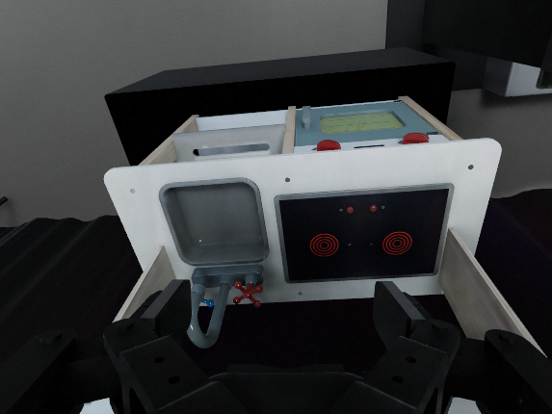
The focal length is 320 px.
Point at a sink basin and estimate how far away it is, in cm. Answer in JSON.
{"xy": [200, 211], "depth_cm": 59.4}
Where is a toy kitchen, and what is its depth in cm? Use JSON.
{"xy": [381, 166], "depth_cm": 48.1}
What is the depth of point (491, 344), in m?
0.10
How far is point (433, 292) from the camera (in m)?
0.61
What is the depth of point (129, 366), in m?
0.07
